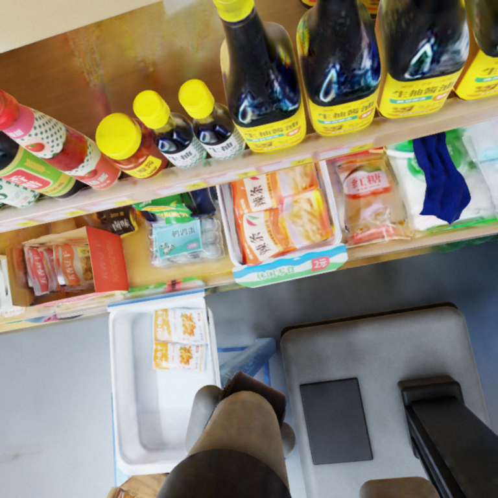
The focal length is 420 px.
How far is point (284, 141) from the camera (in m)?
0.504
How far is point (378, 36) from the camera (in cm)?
44.1
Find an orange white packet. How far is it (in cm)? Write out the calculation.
Pixel: (185, 323)
Edge pixels: (180, 308), (180, 343)
Apparent size = 343 − 308 = 35 px
True size ≈ 7.4 cm
Distance = focal length × true size ÷ apparent size = 420 × 7.4 ÷ 35 = 88.8 cm
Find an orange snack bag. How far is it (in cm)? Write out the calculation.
Pixel: (261, 240)
Edge pixels: (240, 240), (328, 215)
Apparent size = √((328 − 240)² + (240 − 215)²) = 91 px
True size ≈ 17.3 cm
Distance = focal length × true size ÷ apparent size = 420 × 17.3 ÷ 91 = 79.8 cm
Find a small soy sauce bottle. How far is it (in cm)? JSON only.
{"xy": [148, 108], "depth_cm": 43.2}
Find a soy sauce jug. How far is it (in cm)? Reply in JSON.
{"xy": [340, 35], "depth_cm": 36.6}
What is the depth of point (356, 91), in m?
0.415
